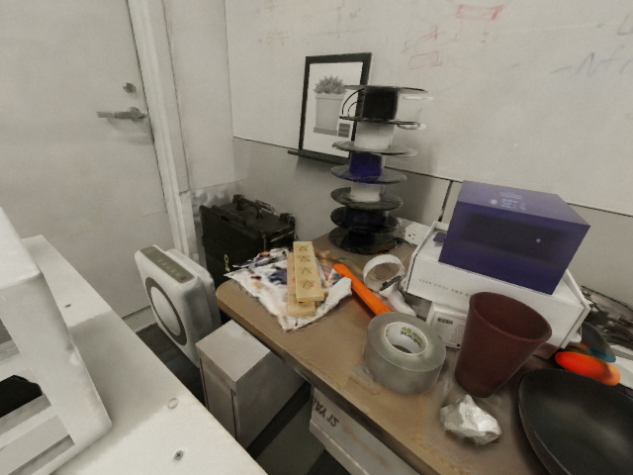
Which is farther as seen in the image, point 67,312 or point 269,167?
point 269,167

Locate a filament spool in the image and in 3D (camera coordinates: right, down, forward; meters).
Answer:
(363, 194), at (0.127, -0.117, 0.719)

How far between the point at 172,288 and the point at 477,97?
3.721ft

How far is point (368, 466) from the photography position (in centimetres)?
81.2

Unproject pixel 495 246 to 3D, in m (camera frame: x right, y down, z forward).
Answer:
(0.259, 0.013, 0.389)

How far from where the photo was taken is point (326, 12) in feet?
2.873

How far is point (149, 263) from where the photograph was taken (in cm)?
108.0

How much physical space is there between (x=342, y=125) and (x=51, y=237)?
4.062ft

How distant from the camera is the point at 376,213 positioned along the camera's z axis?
2.373 ft

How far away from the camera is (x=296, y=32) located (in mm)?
969

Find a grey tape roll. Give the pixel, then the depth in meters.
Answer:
[431, 355], 0.383 meters

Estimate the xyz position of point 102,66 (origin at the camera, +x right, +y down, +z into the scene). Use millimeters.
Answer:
(-824, -658, 1005)

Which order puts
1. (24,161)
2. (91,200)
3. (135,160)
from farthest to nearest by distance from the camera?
1. (135,160)
2. (91,200)
3. (24,161)

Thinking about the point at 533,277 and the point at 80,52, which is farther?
the point at 80,52

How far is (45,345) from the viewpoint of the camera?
7.24 inches

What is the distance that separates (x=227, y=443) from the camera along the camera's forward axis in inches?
9.53

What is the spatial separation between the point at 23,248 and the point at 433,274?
0.485 metres

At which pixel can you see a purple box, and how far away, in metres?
[530,241], 0.365 metres

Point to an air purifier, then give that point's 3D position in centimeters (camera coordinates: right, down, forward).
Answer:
(164,281), at (-58.1, 16.7, 100.4)

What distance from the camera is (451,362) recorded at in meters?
0.435

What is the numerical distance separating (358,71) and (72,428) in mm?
1000

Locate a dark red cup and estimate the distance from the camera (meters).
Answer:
[479,367], 0.358 meters
